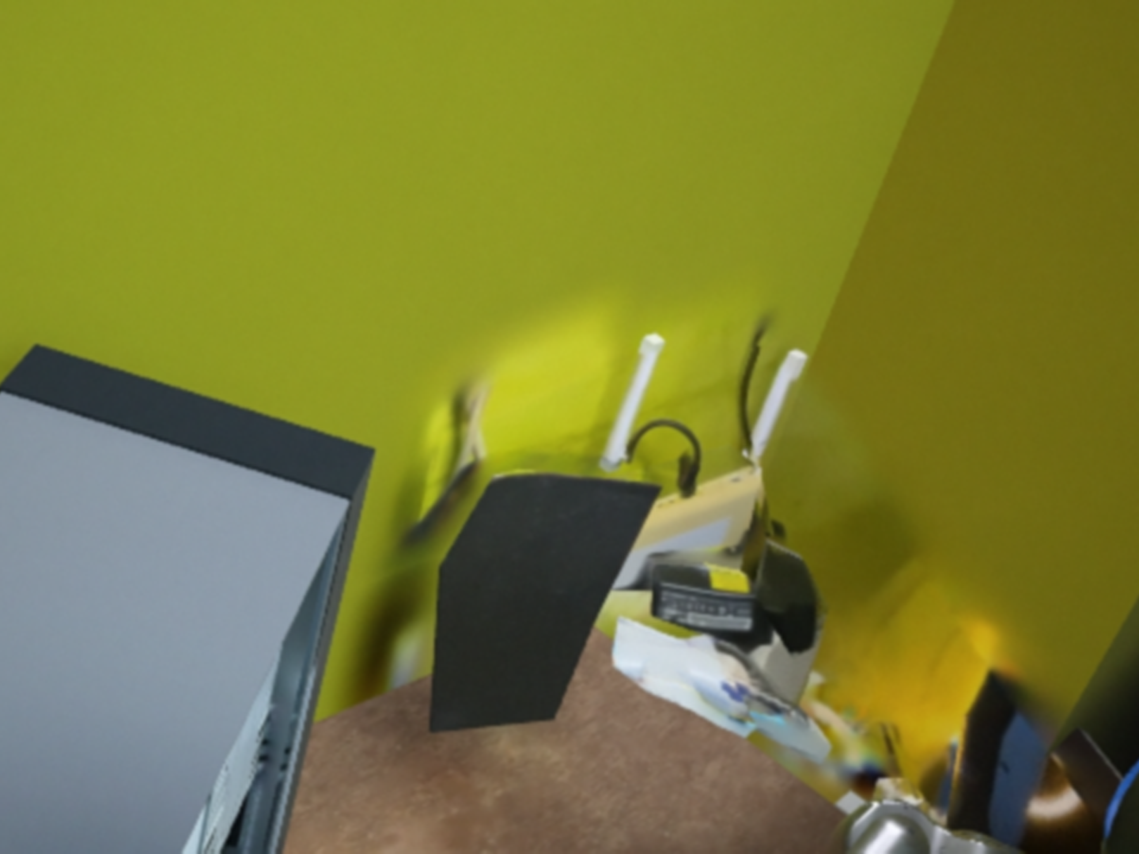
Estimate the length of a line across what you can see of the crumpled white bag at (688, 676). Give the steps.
True span: about 10.6 cm
Edges: (614, 641), (747, 705)
Apparent span = sqrt((747 - 614)^2 + (705 - 641)^2) = 148 px
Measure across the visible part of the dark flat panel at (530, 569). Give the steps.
True span: about 19.7 cm
Edges: (455, 730), (575, 474)
Apparent span = sqrt((575 - 455)^2 + (730 - 474)^2) = 283 px
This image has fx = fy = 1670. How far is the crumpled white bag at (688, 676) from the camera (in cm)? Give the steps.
Distance = focal length * true span / apparent span = 1670 * 10.6 / 148 = 119.6 cm
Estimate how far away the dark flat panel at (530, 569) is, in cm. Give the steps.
Distance = focal length * true span / apparent span = 1670 * 19.7 / 283 = 116.3 cm
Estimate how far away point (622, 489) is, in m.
1.210
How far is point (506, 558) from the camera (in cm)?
114.8
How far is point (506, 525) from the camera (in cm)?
113.7
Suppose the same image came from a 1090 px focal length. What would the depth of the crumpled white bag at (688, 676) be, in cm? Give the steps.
Distance = focal length * true span / apparent span = 1090 * 10.6 / 148 = 78.1 cm
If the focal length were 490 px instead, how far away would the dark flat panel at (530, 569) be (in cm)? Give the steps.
Distance = focal length * true span / apparent span = 490 * 19.7 / 283 = 34.1 cm
